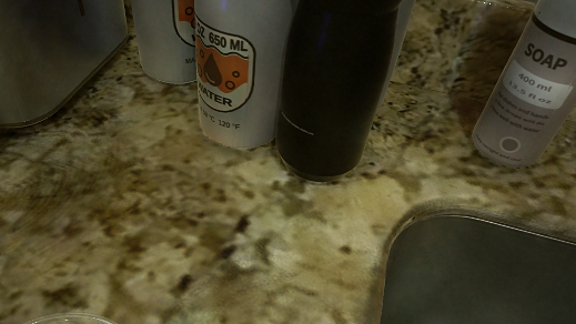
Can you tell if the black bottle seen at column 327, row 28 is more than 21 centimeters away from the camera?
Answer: yes
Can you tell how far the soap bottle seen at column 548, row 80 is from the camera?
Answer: about 34.4 centimeters
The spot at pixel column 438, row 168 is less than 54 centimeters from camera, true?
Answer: yes
